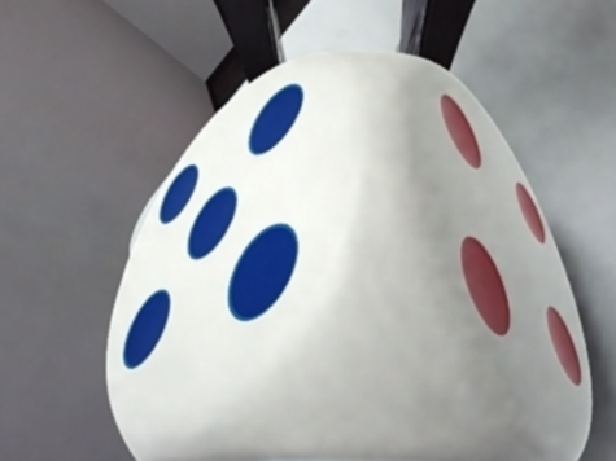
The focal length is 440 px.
depth difference (pixel (x=88, y=128) farther than pixel (x=90, y=269))	16.9 in
the white die at (x=419, y=367) distance from viewpoint	2.1 in
pixel (x=34, y=101) depth estimate	45.8 in
closest to lens, pixel (x=564, y=442) or pixel (x=213, y=131)	pixel (x=564, y=442)
pixel (x=254, y=355) distance to camera	2.2 in
pixel (x=119, y=83) depth estimate	68.5 in
